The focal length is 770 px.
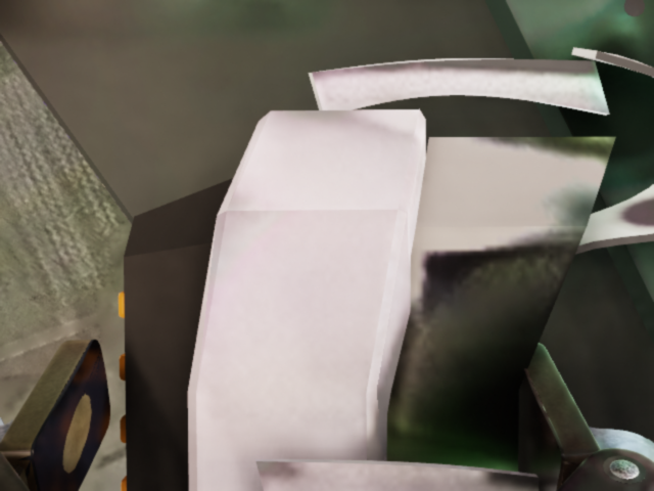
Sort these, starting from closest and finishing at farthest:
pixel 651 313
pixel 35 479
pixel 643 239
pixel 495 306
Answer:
pixel 35 479 < pixel 495 306 < pixel 643 239 < pixel 651 313

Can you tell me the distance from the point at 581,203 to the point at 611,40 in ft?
0.248

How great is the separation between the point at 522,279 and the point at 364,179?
36mm

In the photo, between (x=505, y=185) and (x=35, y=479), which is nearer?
(x=35, y=479)

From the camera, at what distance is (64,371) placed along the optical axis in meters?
0.145

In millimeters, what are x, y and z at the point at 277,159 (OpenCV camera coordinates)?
(-10, -17, 153)

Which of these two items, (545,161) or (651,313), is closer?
(545,161)

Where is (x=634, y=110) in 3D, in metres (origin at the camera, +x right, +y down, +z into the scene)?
(0.082, -0.036, 0.206)

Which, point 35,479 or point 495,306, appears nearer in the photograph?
point 35,479

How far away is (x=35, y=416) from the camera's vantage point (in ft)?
0.432

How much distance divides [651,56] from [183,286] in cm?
13.8

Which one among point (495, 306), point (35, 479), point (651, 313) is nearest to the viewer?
point (35, 479)

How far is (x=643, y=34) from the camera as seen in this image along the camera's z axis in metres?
0.205

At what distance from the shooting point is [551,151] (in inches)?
6.40

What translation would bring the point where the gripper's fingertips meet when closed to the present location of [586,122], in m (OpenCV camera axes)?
(0.074, -0.056, 0.031)

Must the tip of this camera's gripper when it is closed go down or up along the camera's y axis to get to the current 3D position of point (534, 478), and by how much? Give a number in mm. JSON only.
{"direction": "down", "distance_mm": 18}

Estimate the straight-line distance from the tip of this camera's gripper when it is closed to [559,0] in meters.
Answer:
0.115

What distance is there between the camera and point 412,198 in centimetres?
14.9

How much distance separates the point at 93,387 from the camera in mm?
155

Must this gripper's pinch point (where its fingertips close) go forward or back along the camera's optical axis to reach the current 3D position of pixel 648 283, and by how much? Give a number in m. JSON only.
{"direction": "forward", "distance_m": 0.033}

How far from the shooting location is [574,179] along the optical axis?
15.6 centimetres

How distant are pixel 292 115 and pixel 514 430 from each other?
78 millimetres

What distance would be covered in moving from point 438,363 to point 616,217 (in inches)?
2.69

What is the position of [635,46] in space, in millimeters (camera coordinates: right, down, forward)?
(82, -53, 205)

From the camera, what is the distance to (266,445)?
0.469ft

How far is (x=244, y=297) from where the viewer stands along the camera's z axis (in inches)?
5.62
